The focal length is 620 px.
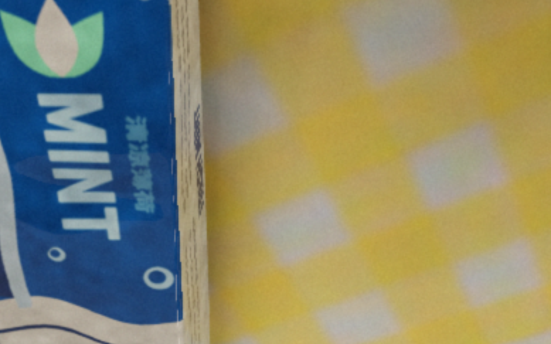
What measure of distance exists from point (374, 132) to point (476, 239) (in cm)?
6.1

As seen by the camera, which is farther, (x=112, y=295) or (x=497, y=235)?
(x=497, y=235)

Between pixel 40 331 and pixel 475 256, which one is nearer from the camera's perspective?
pixel 40 331

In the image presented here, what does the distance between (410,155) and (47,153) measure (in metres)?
0.113

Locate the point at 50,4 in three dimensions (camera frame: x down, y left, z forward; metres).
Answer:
(-0.033, 0.045, 0.121)

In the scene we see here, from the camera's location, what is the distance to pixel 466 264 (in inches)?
9.00

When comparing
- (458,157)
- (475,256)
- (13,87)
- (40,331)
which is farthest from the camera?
(475,256)

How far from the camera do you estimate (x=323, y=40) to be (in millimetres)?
176

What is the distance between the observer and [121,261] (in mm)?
161

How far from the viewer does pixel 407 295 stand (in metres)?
0.237

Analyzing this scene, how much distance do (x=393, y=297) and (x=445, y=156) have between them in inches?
2.55

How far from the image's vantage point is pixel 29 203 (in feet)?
0.489

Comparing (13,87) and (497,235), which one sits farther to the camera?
(497,235)

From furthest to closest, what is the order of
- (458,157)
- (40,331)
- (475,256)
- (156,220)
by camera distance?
1. (475,256)
2. (458,157)
3. (40,331)
4. (156,220)

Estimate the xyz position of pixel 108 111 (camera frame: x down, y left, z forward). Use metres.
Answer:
(-0.013, 0.037, 0.135)

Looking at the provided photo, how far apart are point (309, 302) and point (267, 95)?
0.090m

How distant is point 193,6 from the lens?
156 mm

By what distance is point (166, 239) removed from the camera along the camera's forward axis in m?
0.157

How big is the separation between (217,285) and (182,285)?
6.3cm

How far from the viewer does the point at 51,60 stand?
0.420 feet

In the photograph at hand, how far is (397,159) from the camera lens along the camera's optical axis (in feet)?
0.658

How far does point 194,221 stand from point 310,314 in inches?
3.10

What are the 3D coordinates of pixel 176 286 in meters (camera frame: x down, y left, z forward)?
(0.031, 0.027, 0.167)
